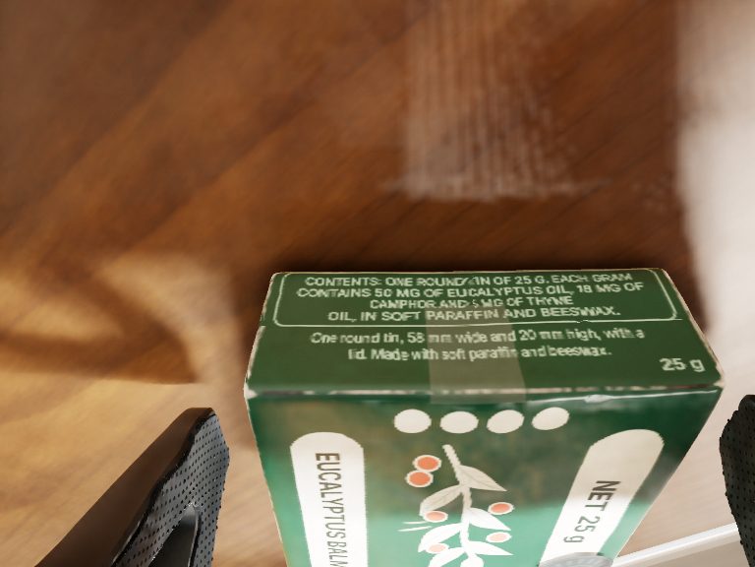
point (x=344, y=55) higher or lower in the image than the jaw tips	Higher.
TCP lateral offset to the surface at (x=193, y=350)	5 cm left.
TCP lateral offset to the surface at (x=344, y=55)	2 cm left.
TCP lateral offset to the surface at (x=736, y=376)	5 cm right.
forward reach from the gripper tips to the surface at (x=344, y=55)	1 cm.
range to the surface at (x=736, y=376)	11 cm.
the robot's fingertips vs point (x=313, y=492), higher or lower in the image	Higher.
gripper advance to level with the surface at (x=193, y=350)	1 cm.
